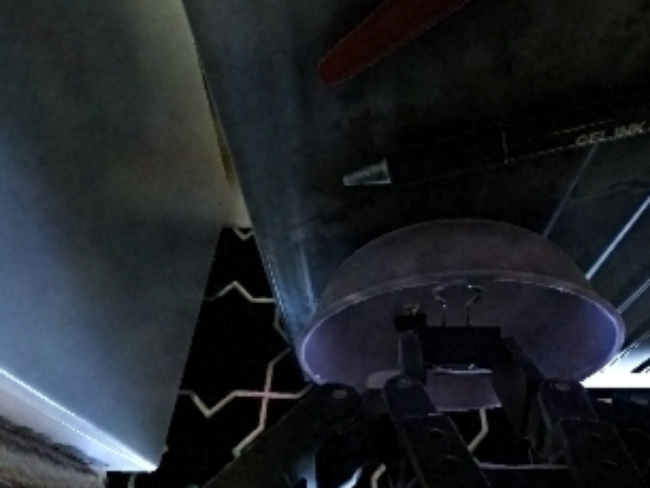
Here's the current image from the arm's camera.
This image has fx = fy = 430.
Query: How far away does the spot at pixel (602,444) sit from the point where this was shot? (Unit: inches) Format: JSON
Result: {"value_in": 3.1}
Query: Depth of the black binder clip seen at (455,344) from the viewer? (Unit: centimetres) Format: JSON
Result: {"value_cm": 15.1}
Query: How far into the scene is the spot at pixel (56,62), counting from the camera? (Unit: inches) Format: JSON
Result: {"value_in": 7.9}
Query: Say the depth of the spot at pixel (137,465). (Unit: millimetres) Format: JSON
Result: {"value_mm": 290}
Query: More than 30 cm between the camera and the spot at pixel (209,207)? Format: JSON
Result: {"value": true}
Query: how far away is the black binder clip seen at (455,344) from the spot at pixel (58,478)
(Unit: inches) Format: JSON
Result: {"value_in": 8.9}
